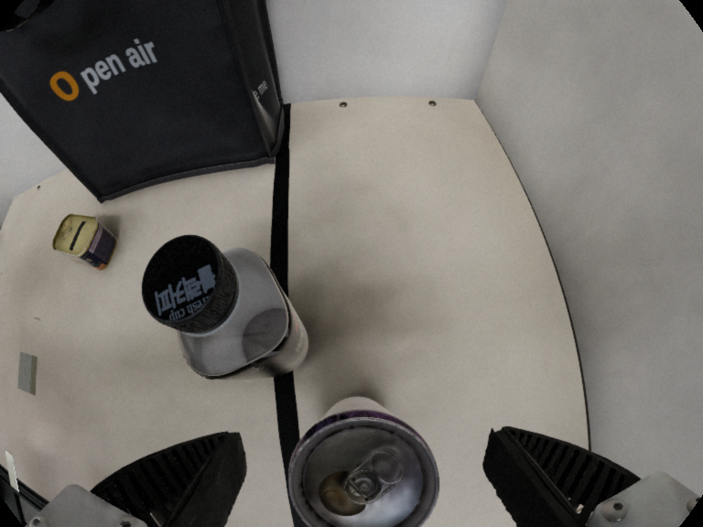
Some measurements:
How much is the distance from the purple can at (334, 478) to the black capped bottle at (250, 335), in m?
Approximately 0.07 meters.
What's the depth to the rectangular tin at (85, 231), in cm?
Somewhere near 25 centimeters.
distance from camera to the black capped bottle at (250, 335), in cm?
13 centimeters.
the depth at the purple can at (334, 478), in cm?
8 centimeters from the camera.
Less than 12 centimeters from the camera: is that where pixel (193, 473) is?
Yes.
